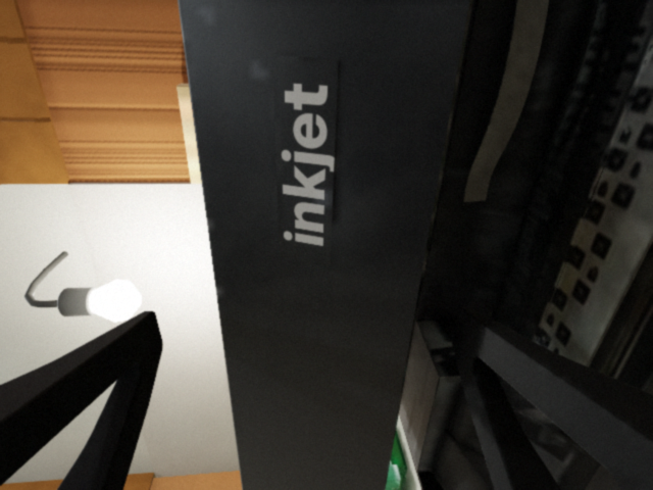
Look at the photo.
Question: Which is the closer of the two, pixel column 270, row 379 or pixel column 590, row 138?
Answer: Pixel column 270, row 379 is in front.

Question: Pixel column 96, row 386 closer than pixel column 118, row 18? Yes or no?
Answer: yes

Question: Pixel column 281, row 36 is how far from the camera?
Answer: 0.07 m.

